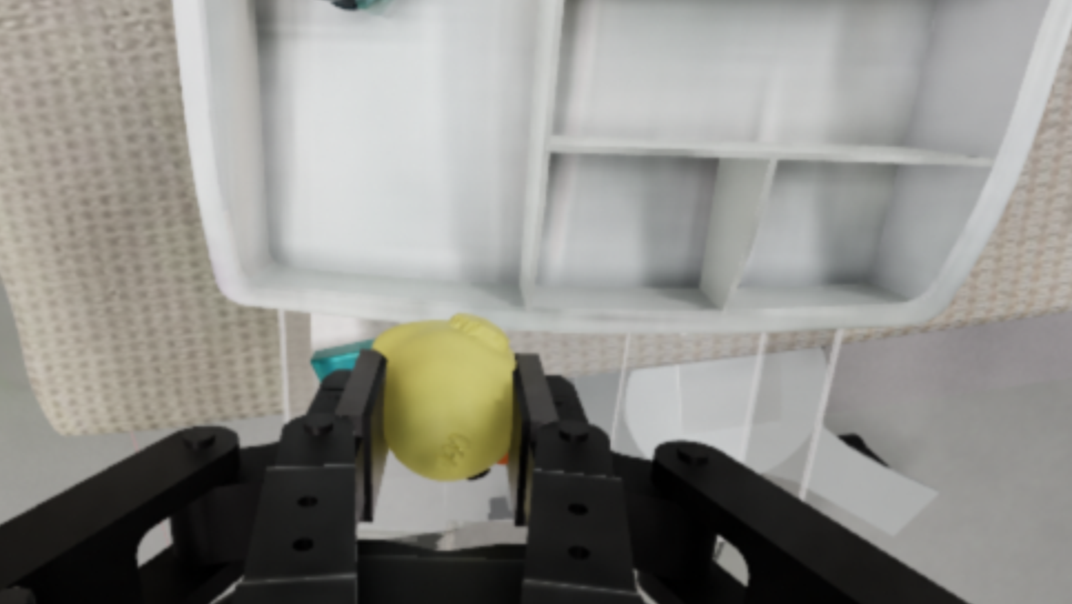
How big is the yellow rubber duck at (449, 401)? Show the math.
True size ~ 3.4 cm
Edges: (440, 320), (459, 479)
Size in the image = sqrt((459 - 440)**2 + (479 - 320)**2) = 160 px
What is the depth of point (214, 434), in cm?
11.5
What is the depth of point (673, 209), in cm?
22.7
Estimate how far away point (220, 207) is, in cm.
19.4
